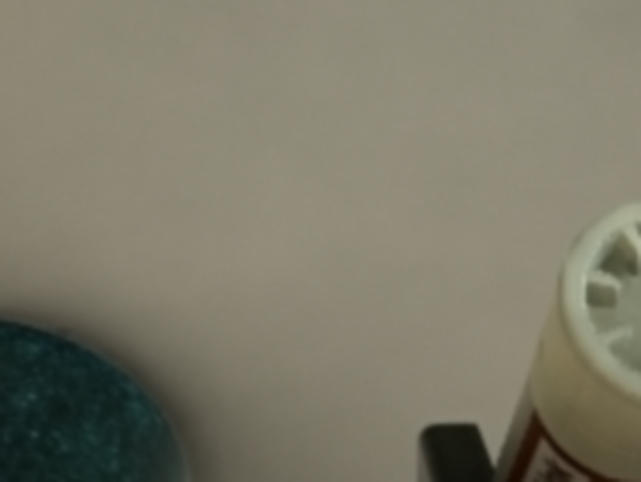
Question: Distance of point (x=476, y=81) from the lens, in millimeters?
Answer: Its depth is about 269 millimeters.

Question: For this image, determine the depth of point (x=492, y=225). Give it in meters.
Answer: I'd estimate 0.287 meters.

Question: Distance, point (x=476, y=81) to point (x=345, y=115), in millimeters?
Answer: Close to 28 millimeters.

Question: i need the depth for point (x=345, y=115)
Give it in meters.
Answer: Maybe 0.275 meters.

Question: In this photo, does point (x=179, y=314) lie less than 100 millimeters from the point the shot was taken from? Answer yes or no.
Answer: No

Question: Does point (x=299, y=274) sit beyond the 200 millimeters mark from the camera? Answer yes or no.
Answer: Yes

